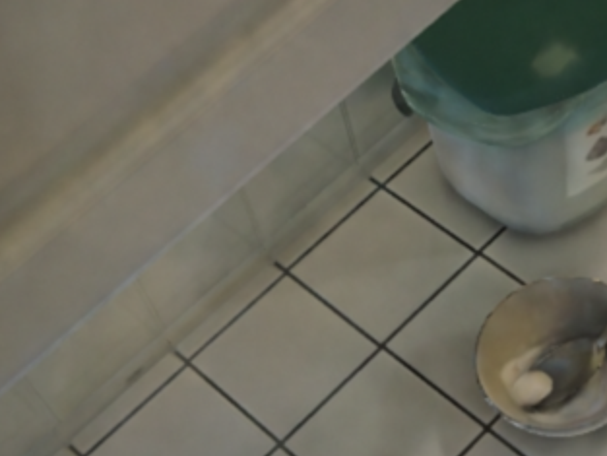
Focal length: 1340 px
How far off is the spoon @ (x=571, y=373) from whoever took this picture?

0.976 metres

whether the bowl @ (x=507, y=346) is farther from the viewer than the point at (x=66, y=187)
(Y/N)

Y

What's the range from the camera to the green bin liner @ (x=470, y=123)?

0.925 metres

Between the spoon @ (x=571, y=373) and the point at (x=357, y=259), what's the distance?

0.212 metres

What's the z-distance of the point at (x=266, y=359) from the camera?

1.059 metres

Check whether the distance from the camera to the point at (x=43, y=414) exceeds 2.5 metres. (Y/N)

N

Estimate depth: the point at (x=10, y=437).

1.018 metres

